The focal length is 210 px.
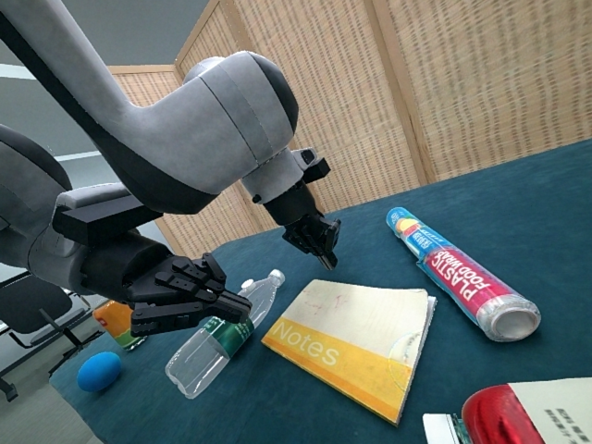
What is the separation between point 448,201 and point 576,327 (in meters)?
0.34

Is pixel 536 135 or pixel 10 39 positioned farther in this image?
pixel 536 135

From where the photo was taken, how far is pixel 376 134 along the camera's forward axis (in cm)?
85.5

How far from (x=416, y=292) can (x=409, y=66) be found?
805mm

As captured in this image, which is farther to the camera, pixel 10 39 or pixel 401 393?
pixel 401 393

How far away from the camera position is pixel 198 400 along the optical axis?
0.29 meters

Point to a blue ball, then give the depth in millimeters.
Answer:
(103,363), 406 millimeters

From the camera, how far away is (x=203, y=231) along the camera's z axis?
118.1 centimetres

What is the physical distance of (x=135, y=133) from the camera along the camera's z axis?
16.2 centimetres

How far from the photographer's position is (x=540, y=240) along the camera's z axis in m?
0.28

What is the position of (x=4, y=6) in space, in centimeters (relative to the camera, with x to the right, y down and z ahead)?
(-15.7, -11.6, 11.5)

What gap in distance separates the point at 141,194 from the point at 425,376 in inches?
11.86

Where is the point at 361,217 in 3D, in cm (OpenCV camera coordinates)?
(18.7, -1.2, 60.9)

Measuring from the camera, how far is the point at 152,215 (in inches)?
10.01

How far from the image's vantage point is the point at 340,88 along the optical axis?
839 mm

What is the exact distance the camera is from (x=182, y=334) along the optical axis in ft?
1.53

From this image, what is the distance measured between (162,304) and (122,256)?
0.07 m

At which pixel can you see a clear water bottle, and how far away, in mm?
[211,338], 309 mm

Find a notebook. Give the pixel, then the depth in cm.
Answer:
[393,325], 25.2 cm

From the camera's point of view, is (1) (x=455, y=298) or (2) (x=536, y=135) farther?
(2) (x=536, y=135)
